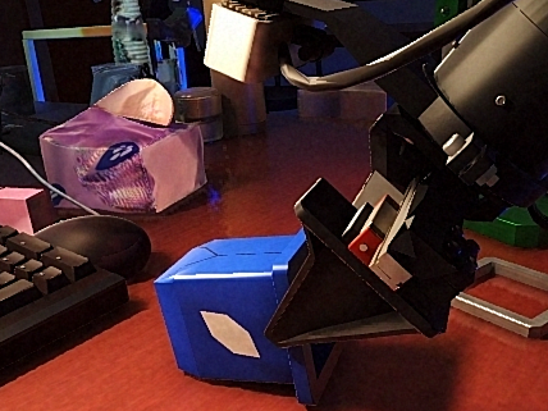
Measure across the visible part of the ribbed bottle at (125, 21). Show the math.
Actual size ≈ 4.8 cm
Endpoints: (111, 23), (142, 19)
Size in the image = √((142 - 111)² + (23 - 19)²) = 31 px
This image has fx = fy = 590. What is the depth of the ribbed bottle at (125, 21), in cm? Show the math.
Distance = focal length × actual size / size in the image = 590 × 4.8 / 31 = 91.4 cm
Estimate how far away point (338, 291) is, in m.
0.218
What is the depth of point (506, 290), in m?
0.344
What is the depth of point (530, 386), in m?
0.263
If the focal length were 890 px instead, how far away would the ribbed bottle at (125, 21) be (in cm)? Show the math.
Distance = focal length × actual size / size in the image = 890 × 4.8 / 31 = 137.8 cm
